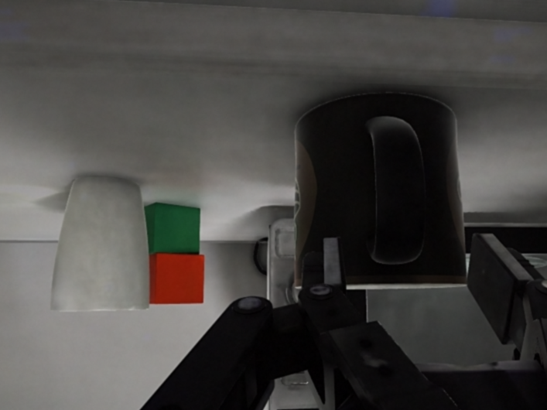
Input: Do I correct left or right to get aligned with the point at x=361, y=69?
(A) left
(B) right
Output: A
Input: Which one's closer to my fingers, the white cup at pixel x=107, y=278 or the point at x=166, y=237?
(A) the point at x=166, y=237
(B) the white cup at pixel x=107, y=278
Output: B
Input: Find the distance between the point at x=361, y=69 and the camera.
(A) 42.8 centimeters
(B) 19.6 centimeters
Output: B
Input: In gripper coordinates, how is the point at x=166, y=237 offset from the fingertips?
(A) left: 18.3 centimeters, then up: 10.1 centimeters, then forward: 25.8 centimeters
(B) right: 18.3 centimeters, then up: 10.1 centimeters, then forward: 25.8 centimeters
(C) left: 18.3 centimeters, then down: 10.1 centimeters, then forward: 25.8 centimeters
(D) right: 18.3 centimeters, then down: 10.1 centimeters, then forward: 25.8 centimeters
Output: C
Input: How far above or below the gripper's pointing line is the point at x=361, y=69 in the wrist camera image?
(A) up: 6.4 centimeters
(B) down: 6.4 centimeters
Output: A
